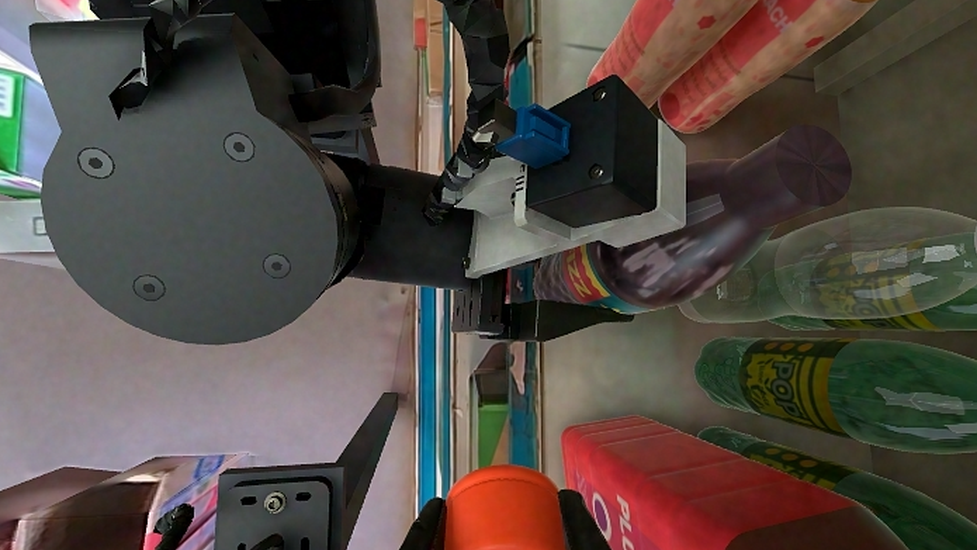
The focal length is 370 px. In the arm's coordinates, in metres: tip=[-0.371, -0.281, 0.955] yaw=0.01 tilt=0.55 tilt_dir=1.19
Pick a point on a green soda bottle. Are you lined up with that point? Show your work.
Green soda bottle: pixel (936, 386)
Spot straight below the gripper: (432, 346)
Offset right in the image ~ 0.240 m
Offset up in the image ~ -0.005 m
Image right, in the arm's axes = (cos(yaw), sin(yaw)) = (cos(0.01), sin(0.01)) = (1.000, 0.010)
Image up, in the arm's axes = (-sin(yaw), cos(yaw)) = (-0.010, 1.000)
Move = offset right * image right + offset up * image up = 0.240 * (1.000, 0.010) + (-0.005) * (-0.010, 1.000) = (0.240, -0.003) m
Target = tip + move = (-0.371, -0.281) + (0.240, -0.003) = (-0.131, -0.284) m
Distance to move = sqrt(0.240**2 + (-0.003)**2) = 0.240 m
Lined up (within 0.02 m)? 0.240 >= 0.02, so no
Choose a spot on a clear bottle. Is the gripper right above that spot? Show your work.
Clear bottle: pixel (870, 267)
Spot straight below the gripper: (432, 346)
Offset right in the image ~ 0.218 m
Offset up in the image ~ 0.059 m
Image right, in the arm's axes = (cos(yaw), sin(yaw)) = (cos(0.01), sin(0.01)) = (1.000, 0.010)
Image up, in the arm's axes = (-sin(yaw), cos(yaw)) = (-0.010, 1.000)
Move = offset right * image right + offset up * image up = 0.218 * (1.000, 0.010) + 0.059 * (-0.010, 1.000) = (0.217, 0.061) m
Target = tip + move = (-0.371, -0.281) + (0.217, 0.061) = (-0.154, -0.220) m
Distance to move = sqrt(0.217**2 + 0.061**2) = 0.225 m
Lined up (within 0.02 m)? 0.225 >= 0.02, so no
